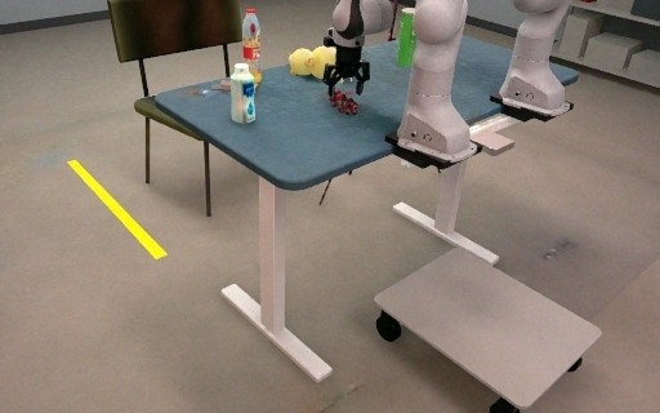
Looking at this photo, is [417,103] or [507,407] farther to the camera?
[507,407]

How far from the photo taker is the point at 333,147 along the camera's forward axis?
1.574 m

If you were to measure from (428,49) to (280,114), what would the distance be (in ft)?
1.583

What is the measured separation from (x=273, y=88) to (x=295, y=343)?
2.908 feet

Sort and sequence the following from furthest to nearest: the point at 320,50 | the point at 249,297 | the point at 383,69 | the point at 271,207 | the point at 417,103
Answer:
the point at 249,297
the point at 383,69
the point at 320,50
the point at 271,207
the point at 417,103

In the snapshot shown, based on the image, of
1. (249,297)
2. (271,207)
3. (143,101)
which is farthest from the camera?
(143,101)

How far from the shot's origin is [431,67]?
147.5 centimetres

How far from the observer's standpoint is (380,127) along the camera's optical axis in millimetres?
1701

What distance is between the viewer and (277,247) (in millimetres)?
1916

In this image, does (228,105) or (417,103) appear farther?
(228,105)

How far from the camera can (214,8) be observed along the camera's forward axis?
113.23 inches

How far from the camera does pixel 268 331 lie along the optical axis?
212.9 cm

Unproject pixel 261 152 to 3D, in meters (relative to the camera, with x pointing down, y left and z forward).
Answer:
(-0.139, 0.179, 1.527)

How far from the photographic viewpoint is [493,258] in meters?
2.570

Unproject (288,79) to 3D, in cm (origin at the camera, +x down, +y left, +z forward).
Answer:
(-42.8, 14.1, 198.8)

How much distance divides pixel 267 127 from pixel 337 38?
1.064 ft

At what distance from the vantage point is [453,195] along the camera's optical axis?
2596 mm

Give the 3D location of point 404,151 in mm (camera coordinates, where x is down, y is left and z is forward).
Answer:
(-149, -202, 1605)

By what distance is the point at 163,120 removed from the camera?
2656mm

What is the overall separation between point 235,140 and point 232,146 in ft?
0.127

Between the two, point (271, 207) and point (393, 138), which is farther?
point (271, 207)

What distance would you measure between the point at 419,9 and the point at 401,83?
65.5 centimetres

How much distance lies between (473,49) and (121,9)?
5.020 ft
